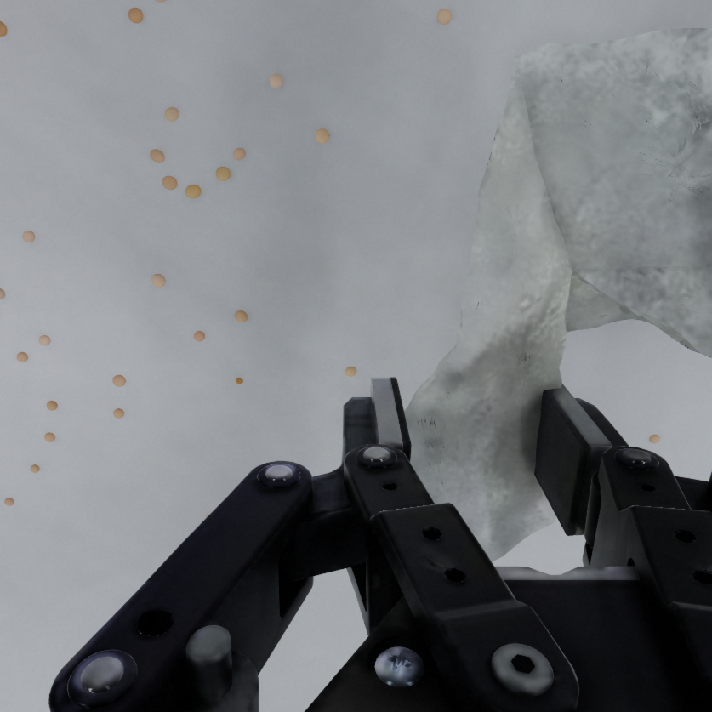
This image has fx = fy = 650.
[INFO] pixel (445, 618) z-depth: 74 millimeters
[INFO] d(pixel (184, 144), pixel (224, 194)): 19 millimeters
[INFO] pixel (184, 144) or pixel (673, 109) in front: pixel (673, 109)
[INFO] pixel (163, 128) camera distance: 197 millimeters
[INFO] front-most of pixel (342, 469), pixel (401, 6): pixel (342, 469)
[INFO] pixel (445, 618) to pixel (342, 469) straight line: 55 millimeters
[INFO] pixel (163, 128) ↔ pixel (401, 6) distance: 78 millimeters
